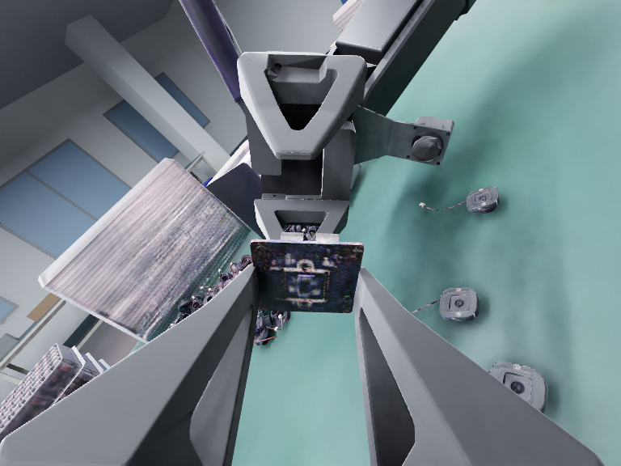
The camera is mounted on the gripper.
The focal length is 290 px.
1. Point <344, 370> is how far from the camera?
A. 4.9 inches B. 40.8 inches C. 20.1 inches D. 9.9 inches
D. 9.9 inches
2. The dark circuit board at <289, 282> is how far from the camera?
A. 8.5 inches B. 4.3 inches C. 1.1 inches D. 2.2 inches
B. 4.3 inches
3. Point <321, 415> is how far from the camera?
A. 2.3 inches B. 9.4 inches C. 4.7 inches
B. 9.4 inches
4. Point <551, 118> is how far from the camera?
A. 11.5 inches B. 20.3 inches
A. 11.5 inches
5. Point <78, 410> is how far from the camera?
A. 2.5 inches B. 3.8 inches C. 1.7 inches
C. 1.7 inches
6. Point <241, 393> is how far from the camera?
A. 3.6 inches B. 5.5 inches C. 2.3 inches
A. 3.6 inches
